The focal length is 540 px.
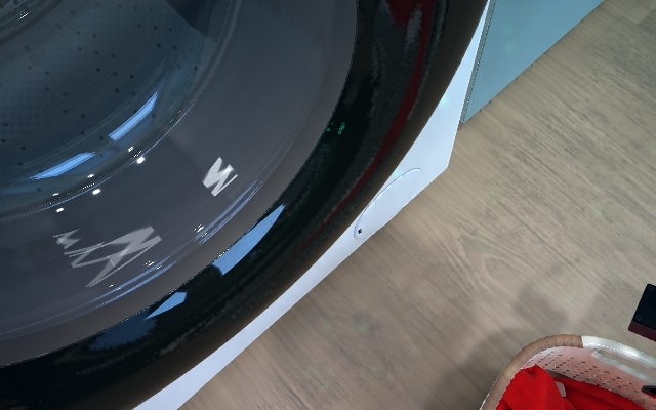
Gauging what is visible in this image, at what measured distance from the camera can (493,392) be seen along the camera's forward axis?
0.49 meters

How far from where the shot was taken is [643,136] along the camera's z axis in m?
0.73

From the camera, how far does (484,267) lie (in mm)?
684

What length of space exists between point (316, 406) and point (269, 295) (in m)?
0.26

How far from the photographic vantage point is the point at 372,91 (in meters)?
0.35

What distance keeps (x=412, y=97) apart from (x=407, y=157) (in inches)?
8.01

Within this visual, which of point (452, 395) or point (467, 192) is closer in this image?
point (452, 395)

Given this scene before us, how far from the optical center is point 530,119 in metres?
0.75

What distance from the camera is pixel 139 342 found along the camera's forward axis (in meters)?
0.38

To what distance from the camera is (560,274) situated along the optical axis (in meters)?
0.67

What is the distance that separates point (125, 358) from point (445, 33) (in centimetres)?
29.7

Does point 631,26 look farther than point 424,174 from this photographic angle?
Yes

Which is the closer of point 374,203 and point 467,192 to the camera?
point 374,203

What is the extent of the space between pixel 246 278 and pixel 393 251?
0.32 metres

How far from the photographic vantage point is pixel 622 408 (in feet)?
1.90

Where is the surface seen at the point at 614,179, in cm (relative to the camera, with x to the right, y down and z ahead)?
(37.4, -3.3, 71.0)

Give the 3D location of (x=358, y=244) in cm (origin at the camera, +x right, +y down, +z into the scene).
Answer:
(3.8, 4.9, 67.8)
